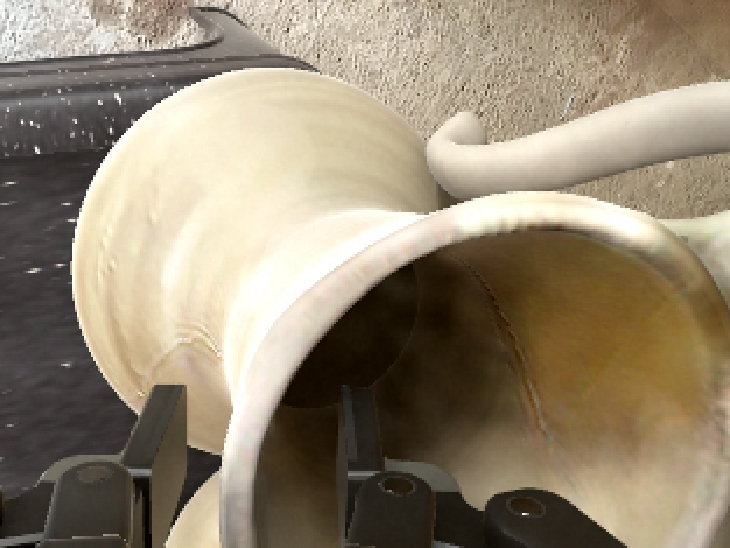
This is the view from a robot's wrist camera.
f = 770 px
Checking the spot at pixel (155, 8) against the spot at pixel (579, 311), the farther from the camera turns out to be the spot at pixel (155, 8).
Out of the spot at pixel (201, 253) and the spot at pixel (579, 108), the one further from the camera is the spot at pixel (579, 108).
The picture puts the spot at pixel (358, 71) at a depth of 27 inches.
From where the picture was taken, the spot at pixel (94, 99) is about 13 inches away.
